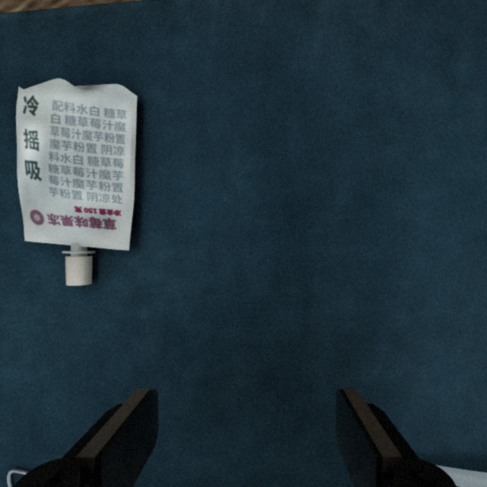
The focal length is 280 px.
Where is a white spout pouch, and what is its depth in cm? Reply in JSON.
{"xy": [71, 123], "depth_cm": 18.4}
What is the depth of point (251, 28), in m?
0.204
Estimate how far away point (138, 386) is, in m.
0.210
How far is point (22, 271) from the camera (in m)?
0.208
